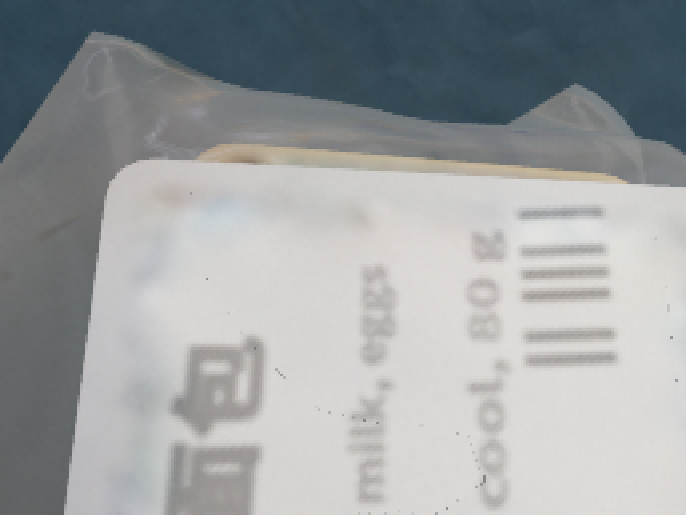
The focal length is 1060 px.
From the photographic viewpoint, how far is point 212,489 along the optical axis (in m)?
0.105

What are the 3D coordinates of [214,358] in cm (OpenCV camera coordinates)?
(-1.3, 1.1, 11.0)

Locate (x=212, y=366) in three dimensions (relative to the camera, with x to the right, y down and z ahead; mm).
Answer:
(-14, 11, 110)

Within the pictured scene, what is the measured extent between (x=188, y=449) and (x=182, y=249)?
0.022 m

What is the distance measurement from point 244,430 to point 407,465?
16 mm

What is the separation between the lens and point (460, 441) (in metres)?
0.109

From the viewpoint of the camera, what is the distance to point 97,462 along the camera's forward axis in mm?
105

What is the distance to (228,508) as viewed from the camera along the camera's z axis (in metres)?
0.105

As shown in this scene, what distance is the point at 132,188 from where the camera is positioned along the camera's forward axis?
11.7 cm

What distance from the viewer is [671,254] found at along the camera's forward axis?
0.118m

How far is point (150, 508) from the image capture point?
10.4 centimetres

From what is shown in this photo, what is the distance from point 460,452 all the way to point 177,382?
0.096ft

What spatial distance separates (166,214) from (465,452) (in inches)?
1.58

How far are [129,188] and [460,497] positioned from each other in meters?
0.048

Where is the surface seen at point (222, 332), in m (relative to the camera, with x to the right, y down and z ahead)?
(-0.013, 0.008, 0.111)

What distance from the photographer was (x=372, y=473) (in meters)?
0.107

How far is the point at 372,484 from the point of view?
0.350ft
